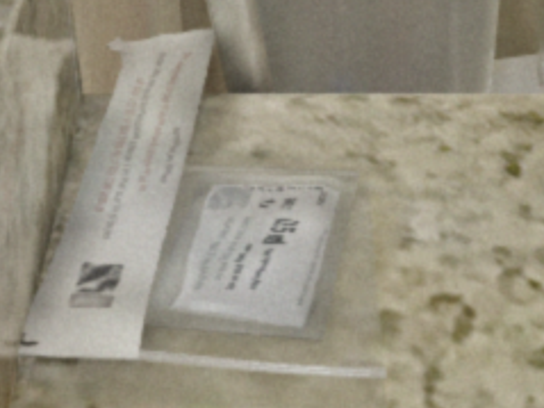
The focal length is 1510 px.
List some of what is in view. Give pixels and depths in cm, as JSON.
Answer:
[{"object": "clear plastic packet", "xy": [290, 231], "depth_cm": 46.3}]

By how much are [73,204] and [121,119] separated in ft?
0.145

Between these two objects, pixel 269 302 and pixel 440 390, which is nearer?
pixel 440 390

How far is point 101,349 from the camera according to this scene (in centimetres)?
41.9

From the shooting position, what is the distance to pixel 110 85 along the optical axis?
753 millimetres

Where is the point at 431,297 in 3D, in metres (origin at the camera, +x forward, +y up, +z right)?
(0.441, -0.027, 0.046)

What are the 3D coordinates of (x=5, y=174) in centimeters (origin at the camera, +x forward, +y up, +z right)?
(40.9, 0.8, -6.9)

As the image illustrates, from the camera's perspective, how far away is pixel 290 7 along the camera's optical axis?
3.414 feet

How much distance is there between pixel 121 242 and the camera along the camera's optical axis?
0.457 meters

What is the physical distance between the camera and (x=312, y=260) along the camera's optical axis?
45.0 cm

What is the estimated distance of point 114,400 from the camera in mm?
409

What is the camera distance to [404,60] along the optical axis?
1074 millimetres

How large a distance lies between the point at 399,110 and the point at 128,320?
0.149 meters

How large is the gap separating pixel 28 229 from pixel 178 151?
75 millimetres

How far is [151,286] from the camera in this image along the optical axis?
439mm
